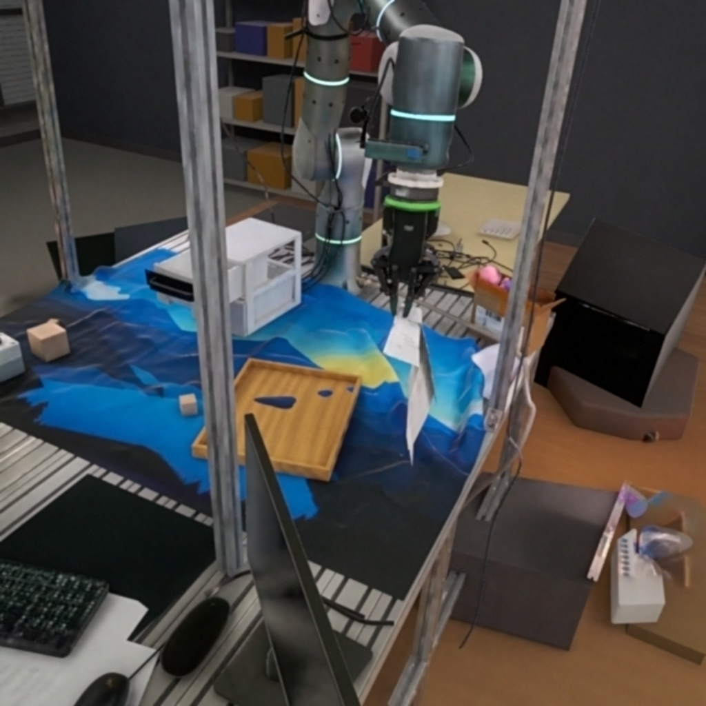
**Question:** What's the depth of the black keyboard located at (x=55, y=598) in this frame? [metres]
**Answer:** 0.94 m.

**Question:** How far is the computer mouse located at (x=215, y=617) from where the picture was taken? [metres]
**Answer:** 0.91 m.

**Question:** Depth of the white drawer cabinet located at (x=247, y=233) from the viewer? [metres]
**Answer:** 1.66 m.

**Question:** From this vantage point, how far off is the paper sheet located at (x=411, y=329)? [metres]
**Answer:** 1.15 m.

